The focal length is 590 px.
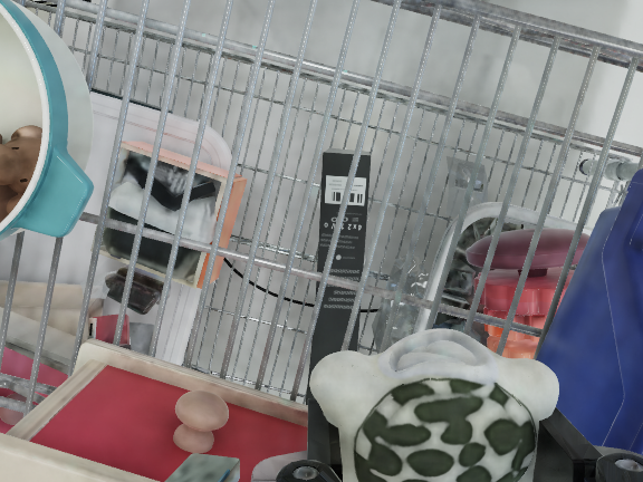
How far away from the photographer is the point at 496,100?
29.4cm

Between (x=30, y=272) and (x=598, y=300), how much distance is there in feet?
2.282

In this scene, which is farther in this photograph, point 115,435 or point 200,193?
point 200,193

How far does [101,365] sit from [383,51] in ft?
0.703

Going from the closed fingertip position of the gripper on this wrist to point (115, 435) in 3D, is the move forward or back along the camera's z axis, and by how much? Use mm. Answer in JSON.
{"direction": "forward", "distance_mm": 88}

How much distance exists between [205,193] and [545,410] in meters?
0.542

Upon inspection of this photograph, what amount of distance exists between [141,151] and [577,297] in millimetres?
508

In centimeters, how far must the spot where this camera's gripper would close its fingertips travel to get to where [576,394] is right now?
11.0

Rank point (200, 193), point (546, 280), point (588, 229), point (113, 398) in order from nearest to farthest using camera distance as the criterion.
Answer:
point (113, 398), point (200, 193), point (546, 280), point (588, 229)

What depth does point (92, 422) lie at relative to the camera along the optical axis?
256 mm

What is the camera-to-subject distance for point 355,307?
0.313 meters

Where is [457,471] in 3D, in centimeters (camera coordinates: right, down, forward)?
(3.1, 5.3, 13.6)

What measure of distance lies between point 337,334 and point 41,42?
2.000ft

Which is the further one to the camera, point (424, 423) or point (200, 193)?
point (200, 193)

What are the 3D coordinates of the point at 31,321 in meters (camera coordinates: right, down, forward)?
(-0.311, 0.087, 0.638)

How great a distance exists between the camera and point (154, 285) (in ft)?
2.333

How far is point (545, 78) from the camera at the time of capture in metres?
0.292

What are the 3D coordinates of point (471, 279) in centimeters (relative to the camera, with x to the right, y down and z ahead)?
(20.1, 5.2, 79.3)

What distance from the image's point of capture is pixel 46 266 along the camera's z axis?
0.749 meters

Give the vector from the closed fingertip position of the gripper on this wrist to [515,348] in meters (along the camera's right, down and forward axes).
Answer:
(0.201, 0.076, 0.534)

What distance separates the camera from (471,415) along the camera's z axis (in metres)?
0.136

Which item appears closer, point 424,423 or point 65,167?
point 424,423

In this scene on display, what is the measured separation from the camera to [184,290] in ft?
2.425

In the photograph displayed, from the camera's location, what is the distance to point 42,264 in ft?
2.457

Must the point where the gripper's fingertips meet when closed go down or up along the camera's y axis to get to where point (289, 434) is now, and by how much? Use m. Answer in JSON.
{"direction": "down", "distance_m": 0.046}

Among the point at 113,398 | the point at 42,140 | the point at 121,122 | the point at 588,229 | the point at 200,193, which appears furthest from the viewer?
the point at 588,229

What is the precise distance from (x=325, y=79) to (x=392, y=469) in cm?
78.1
